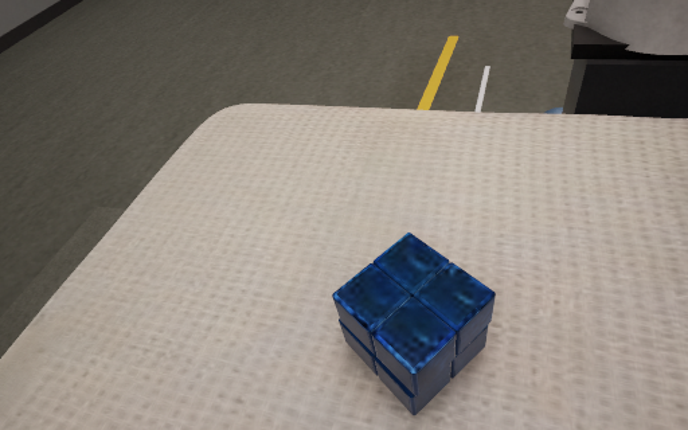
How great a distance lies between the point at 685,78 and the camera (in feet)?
1.382

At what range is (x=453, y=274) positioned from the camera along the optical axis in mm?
228

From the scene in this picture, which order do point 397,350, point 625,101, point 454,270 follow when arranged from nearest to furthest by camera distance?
point 397,350
point 454,270
point 625,101

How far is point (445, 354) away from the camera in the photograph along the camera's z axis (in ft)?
0.690

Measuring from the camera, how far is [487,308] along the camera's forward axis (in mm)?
218

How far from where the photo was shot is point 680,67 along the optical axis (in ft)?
1.365

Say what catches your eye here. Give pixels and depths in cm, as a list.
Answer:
- dark blue cube (403, 341): 20.7 cm

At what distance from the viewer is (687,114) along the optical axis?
1.461 feet

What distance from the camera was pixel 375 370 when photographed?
0.815 feet

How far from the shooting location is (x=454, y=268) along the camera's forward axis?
23.1cm

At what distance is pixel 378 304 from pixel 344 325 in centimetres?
3.7

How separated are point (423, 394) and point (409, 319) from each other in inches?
1.73

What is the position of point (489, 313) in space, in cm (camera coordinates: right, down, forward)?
(7.6, 5.2, 22.6)

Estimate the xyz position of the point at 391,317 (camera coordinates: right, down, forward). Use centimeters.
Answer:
(2.4, 5.2, 21.7)

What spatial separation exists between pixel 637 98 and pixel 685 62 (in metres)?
0.049

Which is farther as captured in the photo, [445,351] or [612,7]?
[612,7]

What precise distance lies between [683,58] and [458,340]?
15.76 inches

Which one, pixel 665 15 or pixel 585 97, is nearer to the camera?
pixel 665 15
